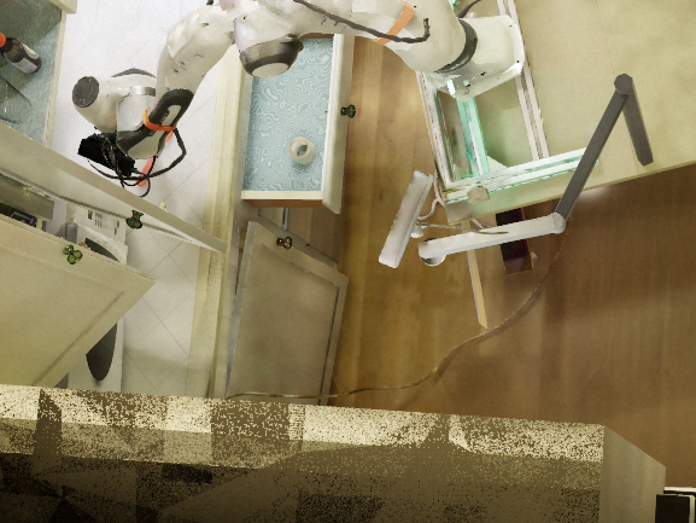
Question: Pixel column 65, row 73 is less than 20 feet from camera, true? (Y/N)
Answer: Y

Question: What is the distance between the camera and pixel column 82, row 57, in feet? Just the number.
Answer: 11.1

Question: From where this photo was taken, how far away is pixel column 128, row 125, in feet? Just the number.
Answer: 9.6

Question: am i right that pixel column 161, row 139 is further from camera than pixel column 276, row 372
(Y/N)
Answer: N

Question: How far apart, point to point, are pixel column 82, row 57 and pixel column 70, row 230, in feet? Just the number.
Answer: 1.8

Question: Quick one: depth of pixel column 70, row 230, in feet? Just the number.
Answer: 9.9

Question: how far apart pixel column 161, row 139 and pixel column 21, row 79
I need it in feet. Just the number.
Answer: 1.1

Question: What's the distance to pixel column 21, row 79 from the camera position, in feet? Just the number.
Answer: 9.9

